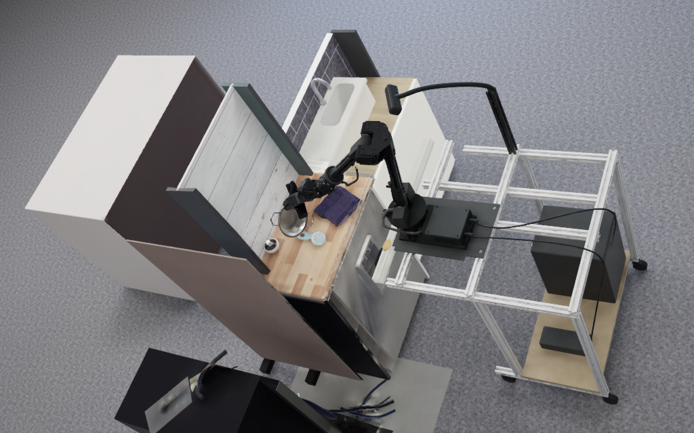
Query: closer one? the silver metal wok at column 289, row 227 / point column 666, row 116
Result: The silver metal wok at column 289, row 227
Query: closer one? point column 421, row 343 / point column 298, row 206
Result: Point column 298, row 206
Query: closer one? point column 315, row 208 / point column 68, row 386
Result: Point column 315, row 208
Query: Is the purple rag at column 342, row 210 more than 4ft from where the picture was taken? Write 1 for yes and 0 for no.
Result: 1
